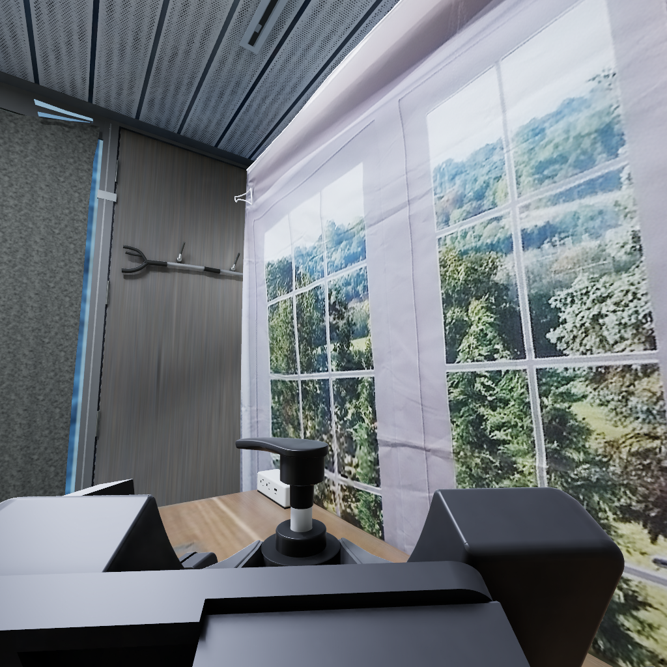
Is the black pump nozzle near (292, 542) less than 20 centimeters from the camera? Write 1 for yes and 0 for no.
1
Tell me: point (419, 327) or point (266, 27), which is nearer the camera?
point (419, 327)
Please tell me the depth of point (503, 178) as seen from the camera.
47 centimeters
